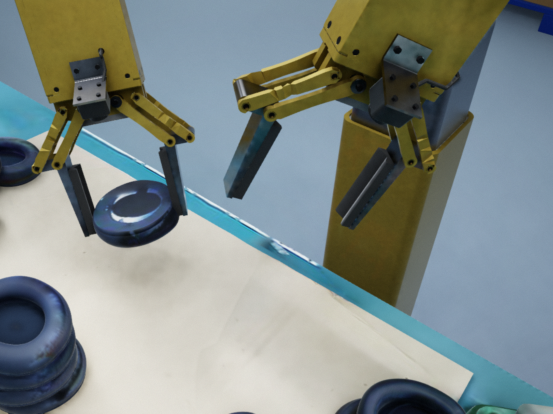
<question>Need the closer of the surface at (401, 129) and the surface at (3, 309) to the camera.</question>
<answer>surface at (401, 129)</answer>
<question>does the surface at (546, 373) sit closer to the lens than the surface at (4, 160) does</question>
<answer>Nope</answer>
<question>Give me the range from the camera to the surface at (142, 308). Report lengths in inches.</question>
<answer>22.4</answer>
